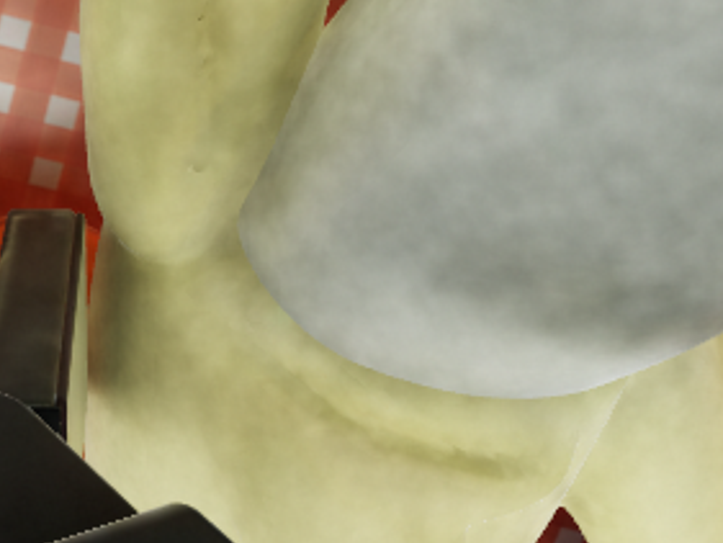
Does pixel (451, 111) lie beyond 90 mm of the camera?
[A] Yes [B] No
A
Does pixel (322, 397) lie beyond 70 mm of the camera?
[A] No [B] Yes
B
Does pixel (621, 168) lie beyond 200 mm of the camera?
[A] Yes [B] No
B
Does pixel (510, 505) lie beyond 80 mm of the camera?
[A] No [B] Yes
B
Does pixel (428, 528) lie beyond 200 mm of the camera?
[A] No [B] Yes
A
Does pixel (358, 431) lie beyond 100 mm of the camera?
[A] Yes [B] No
A
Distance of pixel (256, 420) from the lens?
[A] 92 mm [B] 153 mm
B
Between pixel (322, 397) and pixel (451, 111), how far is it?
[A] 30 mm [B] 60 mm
A
